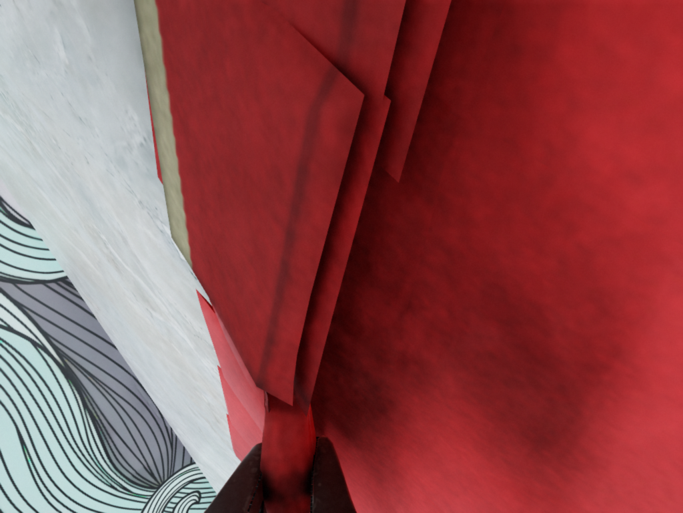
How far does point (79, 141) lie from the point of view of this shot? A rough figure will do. Point (79, 141) sits about 0.22 m away.
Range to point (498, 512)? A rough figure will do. It's 0.14 m away.
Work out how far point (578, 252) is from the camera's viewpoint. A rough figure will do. Around 0.08 m.
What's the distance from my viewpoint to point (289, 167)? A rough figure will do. 0.07 m or so.
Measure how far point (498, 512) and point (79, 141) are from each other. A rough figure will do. About 0.22 m apart.
